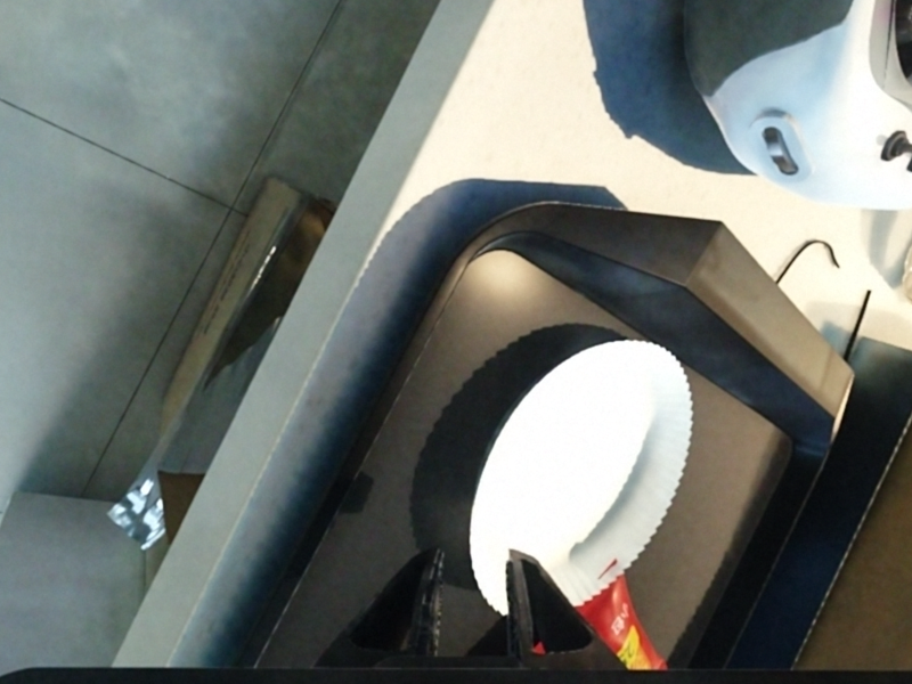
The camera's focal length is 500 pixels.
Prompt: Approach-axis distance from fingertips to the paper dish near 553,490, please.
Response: Looks like 58 millimetres.

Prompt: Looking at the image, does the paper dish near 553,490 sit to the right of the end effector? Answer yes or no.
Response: Yes.

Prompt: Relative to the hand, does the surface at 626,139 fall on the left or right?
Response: The surface at 626,139? right.

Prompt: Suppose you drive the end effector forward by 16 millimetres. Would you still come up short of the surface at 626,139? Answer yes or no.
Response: Yes.

